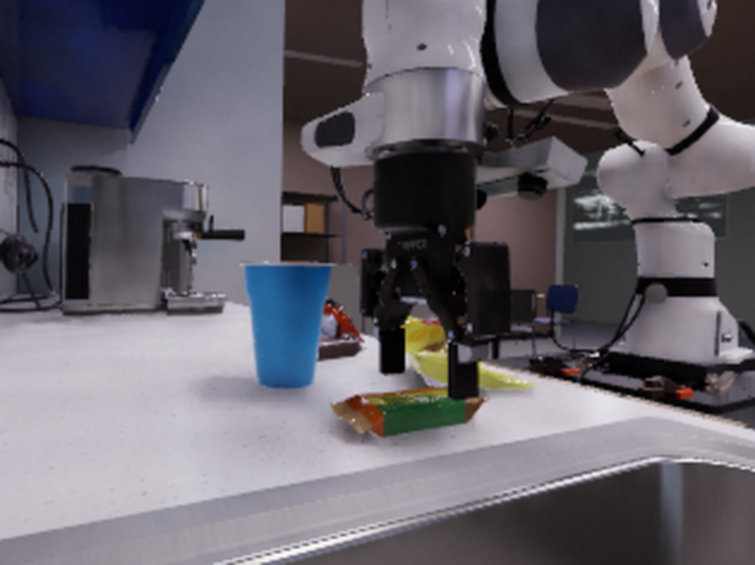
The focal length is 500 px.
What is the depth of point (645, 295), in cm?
87.1
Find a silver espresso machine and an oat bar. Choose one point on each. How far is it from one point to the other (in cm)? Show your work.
Silver espresso machine: pixel (101, 238), depth ≈ 102.5 cm
Oat bar: pixel (377, 410), depth ≈ 33.6 cm
Difference in the image plane ≈ 51.4 cm
Depth difference = 102.5 - 33.6 = 68.9 cm
Distance = √(difference in the image plane² + depth difference²) = √(51.4² + 68.9²) = 86.0 cm
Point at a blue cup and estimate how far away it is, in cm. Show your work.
Position in the image: (286, 360)
Opposite edges: (287, 263), (287, 387)
Size in pixels = 387 - 263 = 124 px
Actual size ≈ 11.6 cm
Distance from the camera = focal length × actual size / size in pixels = 500 × 11.6 / 124 = 46.8 cm
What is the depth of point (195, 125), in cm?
202.0
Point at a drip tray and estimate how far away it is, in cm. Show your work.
Position in the image: (200, 305)
Opposite edges: (167, 302), (224, 302)
Size in pixels = 224 - 167 = 57 px
Actual size ≈ 12.2 cm
Distance from the camera = focal length × actual size / size in pixels = 500 × 12.2 / 57 = 107.0 cm
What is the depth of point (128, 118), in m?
1.751
